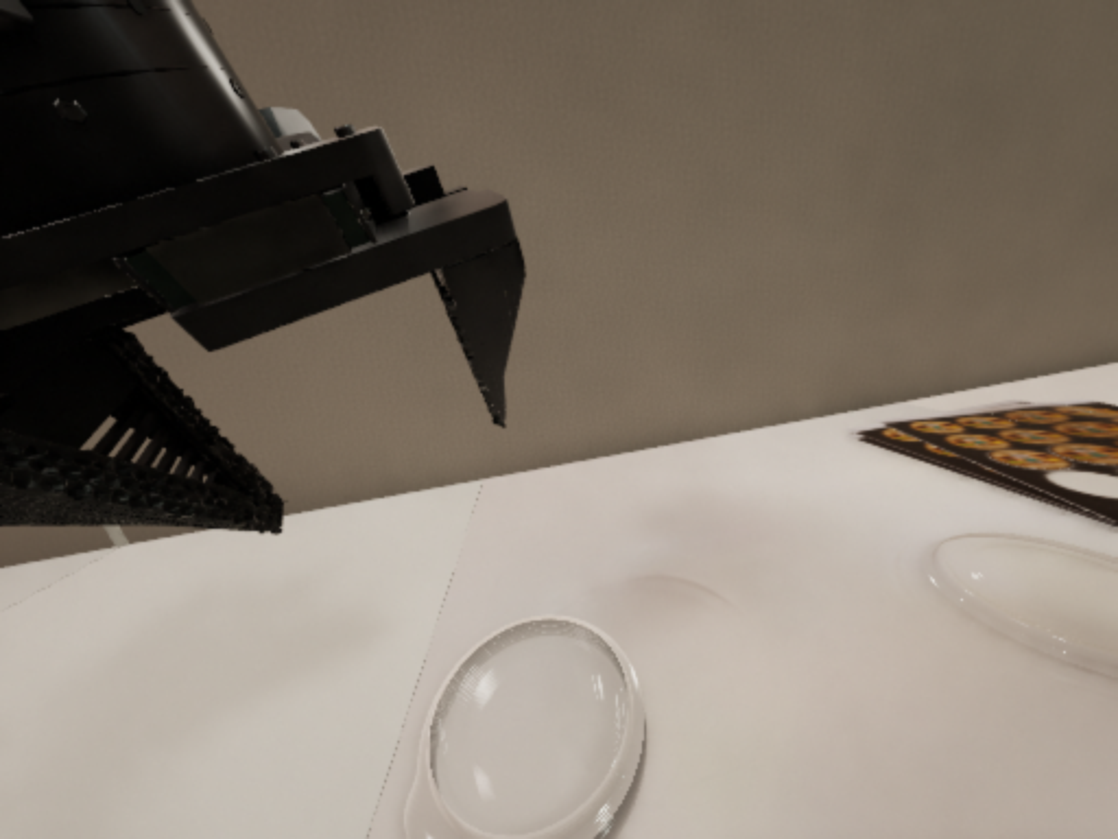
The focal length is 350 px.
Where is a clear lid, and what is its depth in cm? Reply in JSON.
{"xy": [520, 761], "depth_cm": 20.6}
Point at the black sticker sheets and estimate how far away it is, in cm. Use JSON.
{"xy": [874, 431], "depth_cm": 58.7}
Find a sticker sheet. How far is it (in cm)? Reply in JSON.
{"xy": [1038, 420], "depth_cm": 52.9}
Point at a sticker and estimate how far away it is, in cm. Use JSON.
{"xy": [1051, 459], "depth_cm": 42.9}
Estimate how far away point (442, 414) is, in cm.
64.3
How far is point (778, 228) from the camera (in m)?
0.597
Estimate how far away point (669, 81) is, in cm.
53.0
